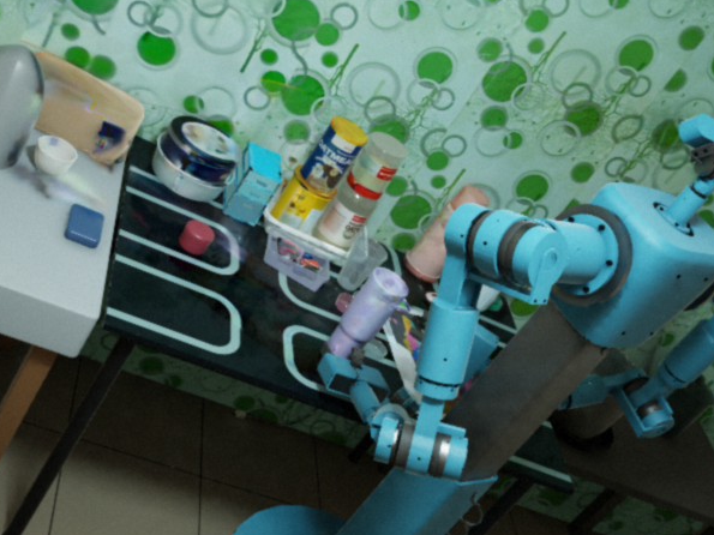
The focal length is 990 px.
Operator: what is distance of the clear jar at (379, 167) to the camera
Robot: 246 cm
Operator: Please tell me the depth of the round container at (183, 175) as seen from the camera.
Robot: 238 cm
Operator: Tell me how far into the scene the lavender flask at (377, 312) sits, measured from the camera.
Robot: 212 cm
